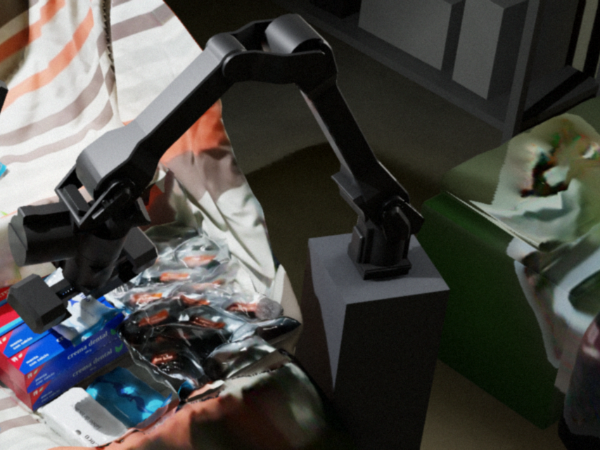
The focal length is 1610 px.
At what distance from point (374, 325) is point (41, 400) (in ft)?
1.379

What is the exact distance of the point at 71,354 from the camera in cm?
194.3

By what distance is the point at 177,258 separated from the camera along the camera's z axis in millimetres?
2085

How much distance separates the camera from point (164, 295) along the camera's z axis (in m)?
2.021

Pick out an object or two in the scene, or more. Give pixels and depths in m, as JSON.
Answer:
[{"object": "clear plastic packet", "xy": [204, 252], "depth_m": 2.092}, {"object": "white soap bar", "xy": [66, 415], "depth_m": 1.903}, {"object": "toothpaste box", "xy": [81, 371], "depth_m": 1.974}]

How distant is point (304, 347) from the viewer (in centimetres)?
215.1

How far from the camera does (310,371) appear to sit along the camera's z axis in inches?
84.16

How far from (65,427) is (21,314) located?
15.5cm

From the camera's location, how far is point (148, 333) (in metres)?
1.962

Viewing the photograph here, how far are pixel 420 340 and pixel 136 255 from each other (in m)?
0.397

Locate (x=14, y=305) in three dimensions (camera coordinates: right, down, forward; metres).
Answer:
(-0.324, 0.091, 1.830)

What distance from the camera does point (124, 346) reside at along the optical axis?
201.2cm

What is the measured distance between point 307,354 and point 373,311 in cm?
17.5

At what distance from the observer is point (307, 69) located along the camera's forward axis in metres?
1.759

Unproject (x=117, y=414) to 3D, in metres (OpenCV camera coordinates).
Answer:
(-0.218, 0.226, 1.921)

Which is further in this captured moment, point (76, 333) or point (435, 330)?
point (435, 330)

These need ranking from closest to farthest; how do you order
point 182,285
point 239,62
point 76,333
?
point 239,62 < point 76,333 < point 182,285

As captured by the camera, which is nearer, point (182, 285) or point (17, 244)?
point (17, 244)
